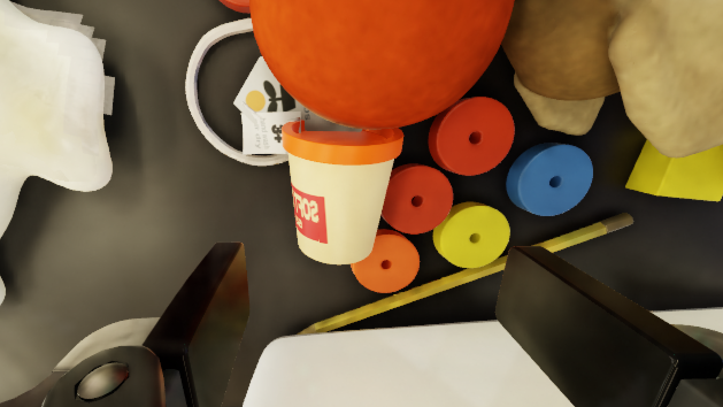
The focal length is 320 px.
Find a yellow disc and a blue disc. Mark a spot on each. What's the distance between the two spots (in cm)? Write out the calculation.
Yellow disc: at (482, 243), depth ≈ 16.5 cm
Blue disc: at (570, 169), depth ≈ 15.2 cm
Gap across the image ≈ 5.1 cm
Depth gap = 16.5 - 15.2 = 1.3 cm
Total distance = sqrt(gap across the image^2 + depth gap^2) = sqrt(5.1^2 + 1.3^2) = 5.3 cm
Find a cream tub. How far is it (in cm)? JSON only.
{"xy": [329, 196], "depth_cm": 12.2}
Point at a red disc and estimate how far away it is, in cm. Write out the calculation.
Position in the image: (475, 144)
Opposite edges: (429, 136), (513, 136)
Span in the image = 513 - 429 = 84 px
Physical span ≈ 3.8 cm
Distance from the camera = focal length * physical span / span in the image = 320 * 3.8 / 84 = 14.5 cm
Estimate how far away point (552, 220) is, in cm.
17.2
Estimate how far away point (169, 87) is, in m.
0.15
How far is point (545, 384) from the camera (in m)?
0.14
